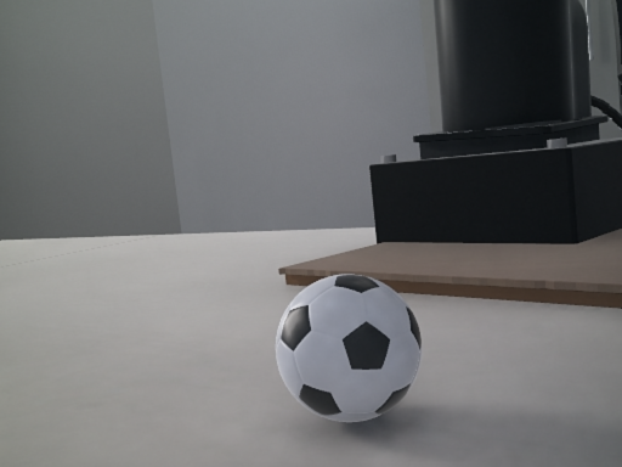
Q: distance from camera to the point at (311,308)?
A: 16.6 centimetres
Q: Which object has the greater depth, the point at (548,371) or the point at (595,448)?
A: The point at (548,371)
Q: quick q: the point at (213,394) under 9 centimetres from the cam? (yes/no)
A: No
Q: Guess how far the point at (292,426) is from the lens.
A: 17.9 centimetres
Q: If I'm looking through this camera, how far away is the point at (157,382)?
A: 22.8 centimetres
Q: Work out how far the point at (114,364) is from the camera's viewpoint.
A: 25.6 centimetres
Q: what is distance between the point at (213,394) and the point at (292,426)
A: 3.9 centimetres
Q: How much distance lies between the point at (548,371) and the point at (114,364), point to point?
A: 14.4 centimetres
